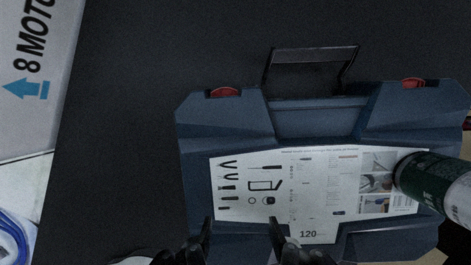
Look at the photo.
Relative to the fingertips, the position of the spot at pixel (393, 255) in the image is lower.
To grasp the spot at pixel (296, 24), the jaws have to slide right.
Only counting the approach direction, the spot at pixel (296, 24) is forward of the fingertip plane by 9.0cm.
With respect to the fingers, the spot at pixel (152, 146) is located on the left.
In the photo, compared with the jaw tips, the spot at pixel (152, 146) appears higher.
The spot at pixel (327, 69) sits 27.9cm from the gripper's fingertips.
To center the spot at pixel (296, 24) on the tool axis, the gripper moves 9.7cm to the right and 27.9cm up.
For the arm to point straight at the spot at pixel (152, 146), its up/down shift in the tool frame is 6.9cm up.
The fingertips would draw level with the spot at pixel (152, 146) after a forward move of 12.1cm.
